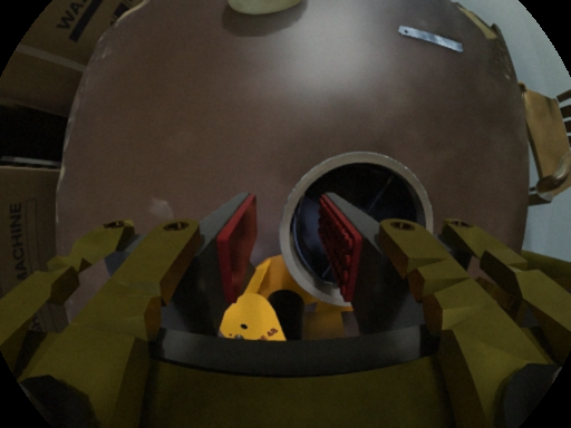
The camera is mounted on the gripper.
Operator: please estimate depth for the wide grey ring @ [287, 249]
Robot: 11.2 cm
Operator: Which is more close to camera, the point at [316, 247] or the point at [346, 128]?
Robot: The point at [316, 247]
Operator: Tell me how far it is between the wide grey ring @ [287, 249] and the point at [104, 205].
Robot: 27.2 cm
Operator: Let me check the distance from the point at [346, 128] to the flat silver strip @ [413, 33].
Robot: 16.6 cm
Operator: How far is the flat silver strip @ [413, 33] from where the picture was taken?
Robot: 16.3 cm
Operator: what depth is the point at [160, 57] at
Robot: 20.4 cm
